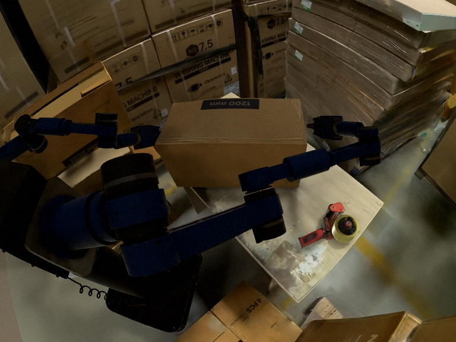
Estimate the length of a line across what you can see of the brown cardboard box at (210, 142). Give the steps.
Physical size: about 54.2 cm
Edges: (155, 142), (306, 142)
Apparent size = 306 - 155 = 151 px
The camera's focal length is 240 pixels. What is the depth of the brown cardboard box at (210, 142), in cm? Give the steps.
Depth = focal length * physical size / apparent size = 240 * 54.2 / 151 = 86.1 cm
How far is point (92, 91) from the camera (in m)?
0.810
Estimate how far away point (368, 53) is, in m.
1.026
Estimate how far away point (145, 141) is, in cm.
81.3
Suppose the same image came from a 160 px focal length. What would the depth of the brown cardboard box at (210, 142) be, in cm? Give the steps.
Depth = focal length * physical size / apparent size = 160 * 54.2 / 151 = 57.4 cm
